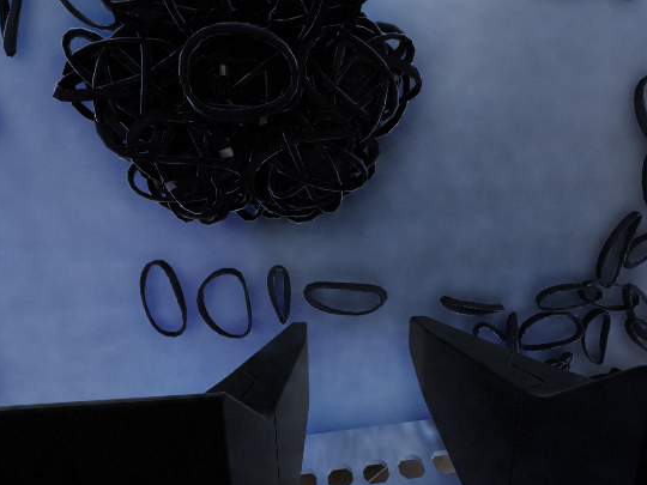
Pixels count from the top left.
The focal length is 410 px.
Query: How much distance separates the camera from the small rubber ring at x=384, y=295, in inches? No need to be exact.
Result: Roughly 5 in.
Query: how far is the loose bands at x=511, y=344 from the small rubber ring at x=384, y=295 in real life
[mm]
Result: They're about 45 mm apart.
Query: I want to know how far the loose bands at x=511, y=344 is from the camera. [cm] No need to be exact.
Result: The camera is 13 cm from the loose bands at x=511, y=344.
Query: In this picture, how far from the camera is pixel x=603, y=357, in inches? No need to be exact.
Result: Somewhere near 5 in.
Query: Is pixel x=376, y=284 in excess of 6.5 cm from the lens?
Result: yep
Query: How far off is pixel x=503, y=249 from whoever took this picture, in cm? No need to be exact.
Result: That's 12 cm.
